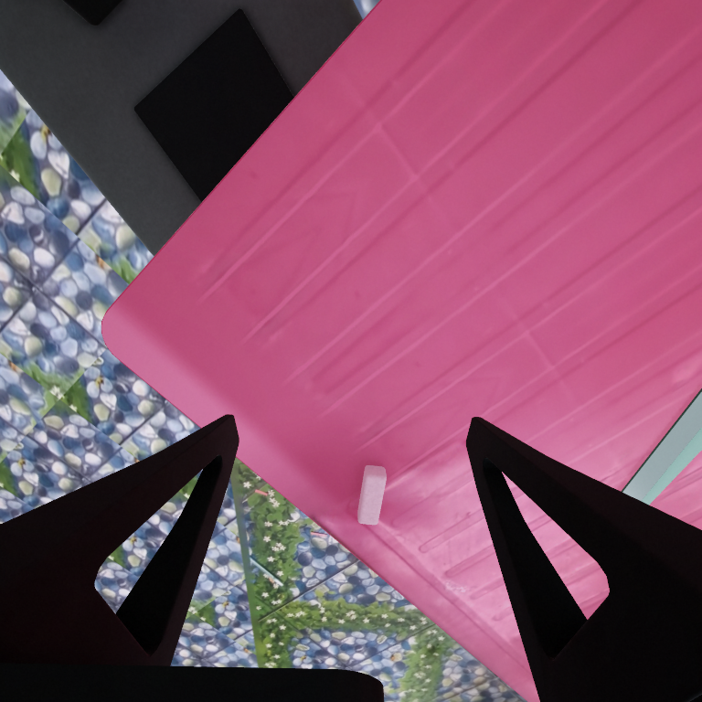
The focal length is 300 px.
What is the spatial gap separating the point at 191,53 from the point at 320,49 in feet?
0.569

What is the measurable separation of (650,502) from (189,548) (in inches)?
13.58

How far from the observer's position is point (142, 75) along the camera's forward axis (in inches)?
16.29

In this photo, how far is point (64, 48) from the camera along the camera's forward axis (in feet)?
1.330

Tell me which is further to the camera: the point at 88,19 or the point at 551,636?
the point at 88,19

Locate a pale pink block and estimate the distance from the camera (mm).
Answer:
(367, 499), 235 mm

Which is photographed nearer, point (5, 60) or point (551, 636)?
point (551, 636)

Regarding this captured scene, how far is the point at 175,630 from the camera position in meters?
0.080

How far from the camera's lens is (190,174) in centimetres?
44.5

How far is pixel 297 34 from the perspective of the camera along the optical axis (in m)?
0.398

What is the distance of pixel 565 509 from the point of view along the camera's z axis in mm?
65

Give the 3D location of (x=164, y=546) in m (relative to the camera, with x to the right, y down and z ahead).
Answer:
(-0.054, 0.057, 0.087)

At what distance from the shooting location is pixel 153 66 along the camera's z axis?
0.410 metres

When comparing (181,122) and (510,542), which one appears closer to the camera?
(510,542)

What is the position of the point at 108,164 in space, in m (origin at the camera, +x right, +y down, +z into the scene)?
(-0.365, -0.281, 0.448)

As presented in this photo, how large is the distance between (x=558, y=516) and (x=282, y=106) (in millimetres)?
536

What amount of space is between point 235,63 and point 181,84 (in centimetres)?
8.1

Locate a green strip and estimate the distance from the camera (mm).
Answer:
(682, 460), 235 mm

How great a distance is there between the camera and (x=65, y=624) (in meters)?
0.049
